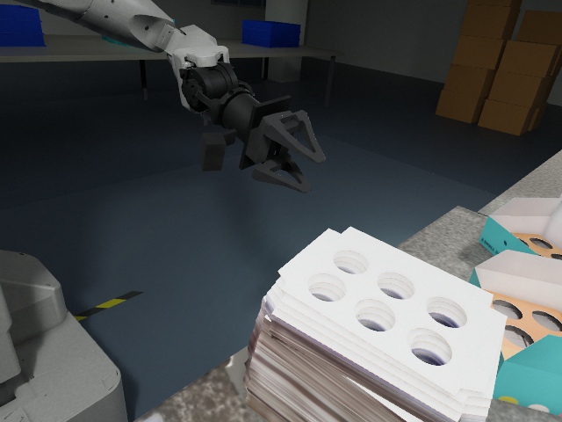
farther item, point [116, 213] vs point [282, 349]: Point [116, 213]
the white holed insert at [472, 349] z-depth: 37.7 cm
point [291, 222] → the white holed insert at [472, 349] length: 173.4 cm
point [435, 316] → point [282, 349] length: 17.3 cm
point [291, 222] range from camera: 210.5 cm
